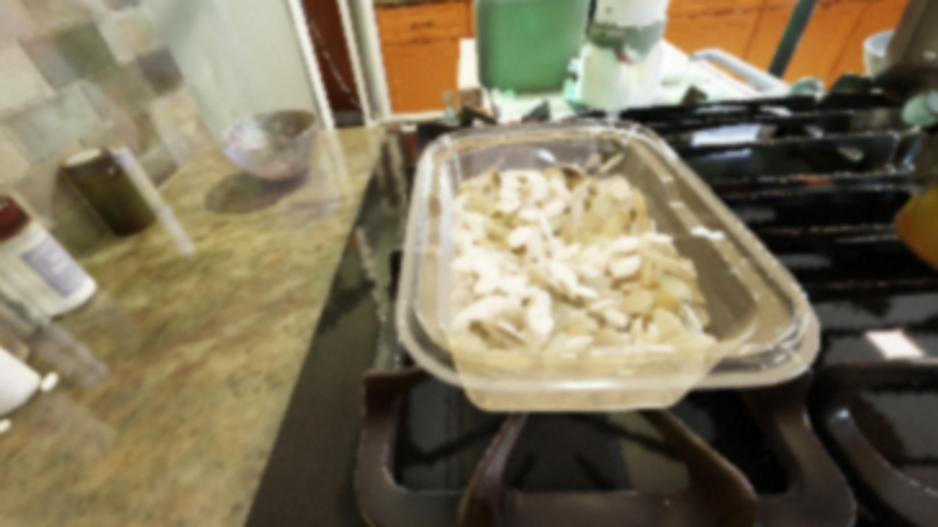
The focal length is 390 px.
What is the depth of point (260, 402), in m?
0.264
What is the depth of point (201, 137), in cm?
61.5
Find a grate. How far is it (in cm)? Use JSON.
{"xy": [705, 515], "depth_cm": 16.2}
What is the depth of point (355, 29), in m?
0.771
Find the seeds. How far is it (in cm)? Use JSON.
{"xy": [664, 296], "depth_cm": 17.0}
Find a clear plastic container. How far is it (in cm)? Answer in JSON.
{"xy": [756, 327], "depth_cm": 12.9}
